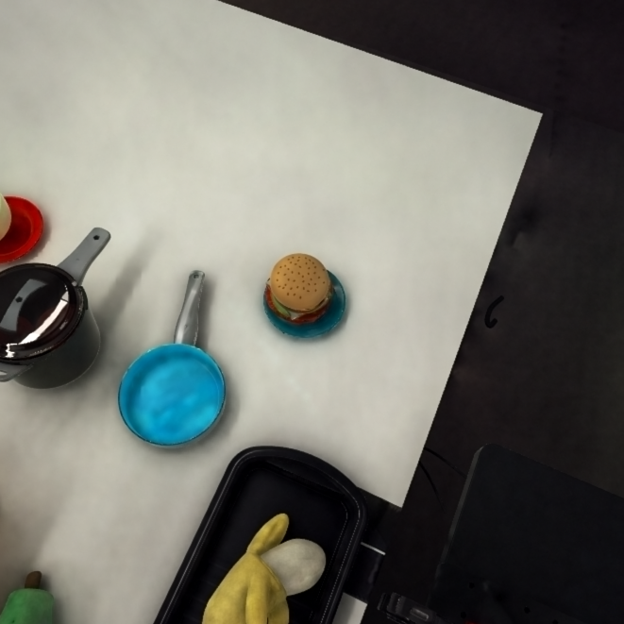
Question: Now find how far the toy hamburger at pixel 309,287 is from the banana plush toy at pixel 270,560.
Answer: Approximately 283 mm

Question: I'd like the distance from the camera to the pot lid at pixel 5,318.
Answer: Approximately 579 mm

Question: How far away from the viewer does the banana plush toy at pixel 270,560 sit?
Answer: Approximately 533 mm

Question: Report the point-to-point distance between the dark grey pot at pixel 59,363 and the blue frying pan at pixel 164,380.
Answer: Approximately 113 mm

